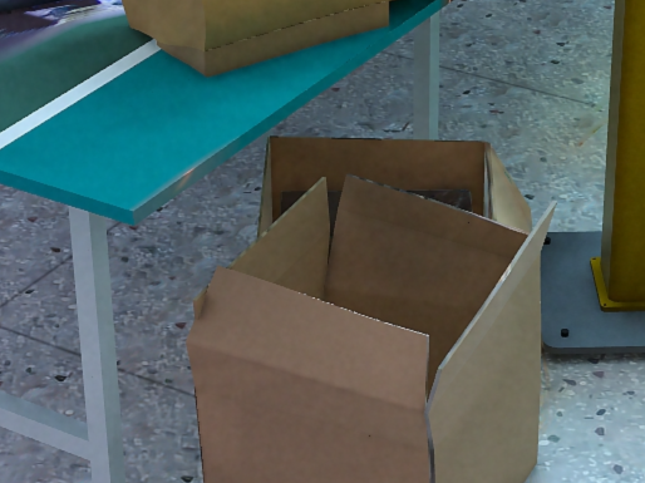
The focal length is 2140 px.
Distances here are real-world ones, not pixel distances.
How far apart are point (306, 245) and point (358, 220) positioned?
120 millimetres

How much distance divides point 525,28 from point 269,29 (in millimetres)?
1959

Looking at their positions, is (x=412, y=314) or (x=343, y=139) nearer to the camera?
(x=412, y=314)

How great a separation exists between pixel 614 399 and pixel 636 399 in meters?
0.042

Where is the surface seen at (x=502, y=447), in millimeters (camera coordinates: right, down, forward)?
(306, 350, 3635)

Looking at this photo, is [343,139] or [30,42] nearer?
[30,42]

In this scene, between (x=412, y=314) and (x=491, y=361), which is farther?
(x=412, y=314)

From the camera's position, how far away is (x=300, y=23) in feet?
11.959

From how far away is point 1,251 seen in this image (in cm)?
452.7

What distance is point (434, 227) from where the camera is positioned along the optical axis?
3716 millimetres

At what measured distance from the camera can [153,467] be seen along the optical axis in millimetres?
3852

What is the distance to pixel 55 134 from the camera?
3407mm

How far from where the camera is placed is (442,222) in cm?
370.1

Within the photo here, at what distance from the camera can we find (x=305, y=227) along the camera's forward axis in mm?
3710

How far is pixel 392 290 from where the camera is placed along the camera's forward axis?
12.403ft

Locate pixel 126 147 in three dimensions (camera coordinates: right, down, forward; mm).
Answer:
(-309, -148, 3366)

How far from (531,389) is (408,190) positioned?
666mm
